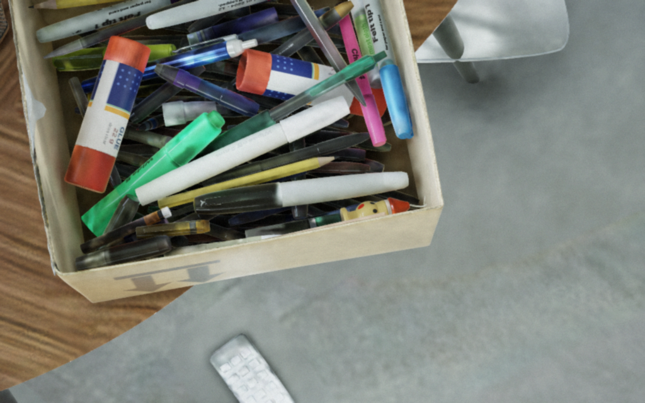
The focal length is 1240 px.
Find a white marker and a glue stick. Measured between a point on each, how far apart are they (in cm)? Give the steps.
White marker: pixel (239, 147), depth ~ 77.6 cm
Glue stick: pixel (108, 97), depth ~ 77.5 cm
Offset across the image ~ 8.8 cm
Depth offset = 77.6 - 77.5 = 0.1 cm
Total distance = sqrt(offset across the image**2 + depth offset**2) = sqrt(8.8**2 + 0.1**2) = 8.8 cm
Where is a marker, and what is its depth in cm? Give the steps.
Position in the image: (320, 186)
Edges: (281, 194), (408, 178)
Size in the image = sqrt((408 - 281)**2 + (194 - 178)**2) = 128 px
Actual size ~ 8.1 cm
Distance = focal length * actual size / size in the image = 1240 * 8.1 / 128 = 78.5 cm
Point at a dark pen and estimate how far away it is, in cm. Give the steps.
Position in the image: (245, 109)
Edges: (155, 67), (257, 111)
Size in the image = sqrt((257 - 155)**2 + (111 - 67)**2) = 111 px
Actual size ~ 7.0 cm
Distance = focal length * actual size / size in the image = 1240 * 7.0 / 111 = 78.2 cm
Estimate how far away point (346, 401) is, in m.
1.258
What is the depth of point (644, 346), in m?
1.274
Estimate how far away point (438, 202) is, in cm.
71.7
